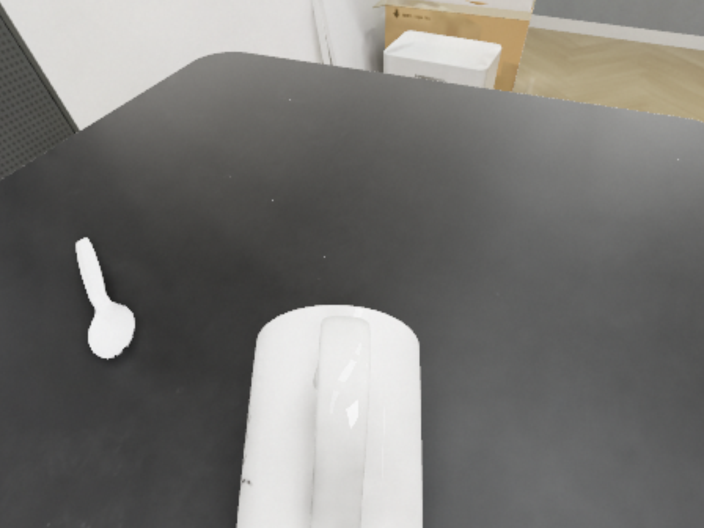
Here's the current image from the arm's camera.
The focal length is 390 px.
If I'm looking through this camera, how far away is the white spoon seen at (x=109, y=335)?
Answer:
Around 276 millimetres.
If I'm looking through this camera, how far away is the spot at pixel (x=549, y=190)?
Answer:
Around 370 millimetres.
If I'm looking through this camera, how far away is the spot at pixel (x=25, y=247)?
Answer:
Around 351 millimetres.
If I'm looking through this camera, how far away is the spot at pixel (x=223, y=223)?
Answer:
Around 359 millimetres.
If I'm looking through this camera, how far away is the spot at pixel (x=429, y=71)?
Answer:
Around 1318 millimetres.
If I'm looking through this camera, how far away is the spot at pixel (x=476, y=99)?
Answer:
Around 512 millimetres.
